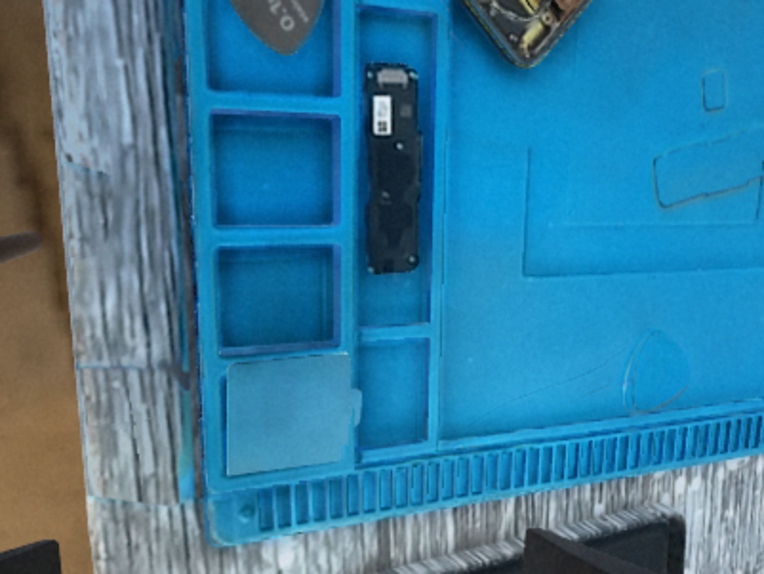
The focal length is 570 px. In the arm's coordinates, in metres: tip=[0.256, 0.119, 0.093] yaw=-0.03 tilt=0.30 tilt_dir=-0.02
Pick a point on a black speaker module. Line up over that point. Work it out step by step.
Black speaker module: at (395, 239)
Going straight down, the gripper lands at: (240, 415)
Error right in the picture ~ 0.056 m
Error up in the picture ~ 0.056 m
Picture right, in the arm's axes = (cos(yaw), sin(yaw)) = (cos(-0.03), sin(-0.03)) = (1.000, -0.030)
Picture up, in the arm's axes = (-sin(yaw), cos(yaw)) = (0.030, 1.000)
Move = error right * picture right + error up * picture up = 0.056 * (1.000, -0.030) + 0.056 * (0.030, 1.000) = (0.058, 0.054) m
New position = tip + move = (0.256, 0.119) + (0.058, 0.054) = (0.314, 0.173) m
Distance to move = sqrt(0.058**2 + 0.054**2) = 0.079 m
Lined up already (within 0.02 m)? 0.079 >= 0.02, so no
